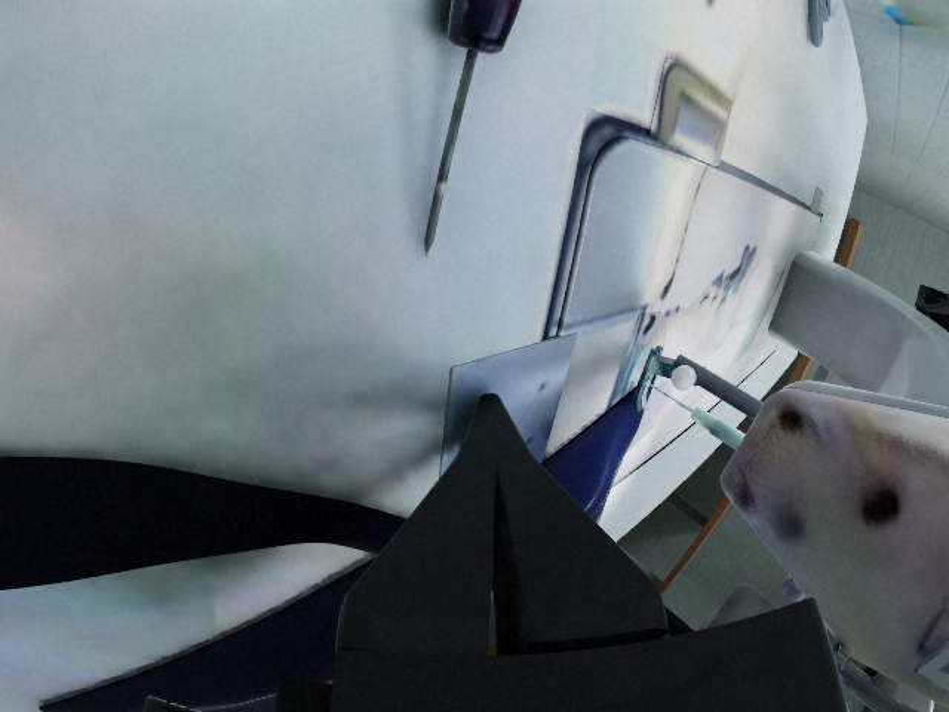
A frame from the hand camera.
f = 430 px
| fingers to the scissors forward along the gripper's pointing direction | 16.1 centimeters |
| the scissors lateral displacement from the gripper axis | right by 21.0 centimeters |
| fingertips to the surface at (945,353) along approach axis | 5.5 centimeters |
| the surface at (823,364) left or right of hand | right |
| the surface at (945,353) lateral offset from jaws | right by 34.3 centimeters |
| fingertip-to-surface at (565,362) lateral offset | right by 2.5 centimeters |
